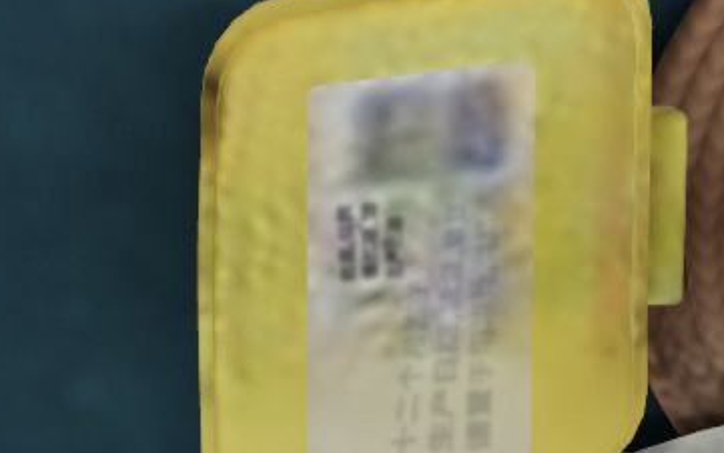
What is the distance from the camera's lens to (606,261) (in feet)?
0.743

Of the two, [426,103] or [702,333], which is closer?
[426,103]

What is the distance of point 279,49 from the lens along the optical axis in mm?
221

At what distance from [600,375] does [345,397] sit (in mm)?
44

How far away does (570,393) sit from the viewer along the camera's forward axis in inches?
9.08

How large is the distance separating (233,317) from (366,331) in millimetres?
22

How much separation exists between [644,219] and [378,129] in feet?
0.159

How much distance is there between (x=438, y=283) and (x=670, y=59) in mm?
69

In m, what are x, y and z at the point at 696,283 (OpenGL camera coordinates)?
(0.066, -0.011, -0.265)

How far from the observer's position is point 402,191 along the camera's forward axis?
22.4cm

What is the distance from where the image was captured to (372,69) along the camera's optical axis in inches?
8.71

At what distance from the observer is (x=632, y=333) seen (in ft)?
0.755

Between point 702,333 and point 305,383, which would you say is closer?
point 305,383

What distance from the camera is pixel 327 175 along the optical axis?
0.224 m

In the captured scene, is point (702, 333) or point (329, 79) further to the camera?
point (702, 333)

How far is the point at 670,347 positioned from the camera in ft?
0.879

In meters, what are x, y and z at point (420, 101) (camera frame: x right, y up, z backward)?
(0.009, 0.020, -0.222)

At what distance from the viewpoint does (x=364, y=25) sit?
0.220 meters

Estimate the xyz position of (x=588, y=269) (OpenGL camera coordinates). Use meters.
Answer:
(0.038, -0.007, -0.227)

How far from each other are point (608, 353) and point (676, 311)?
0.042m

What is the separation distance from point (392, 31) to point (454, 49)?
10 millimetres
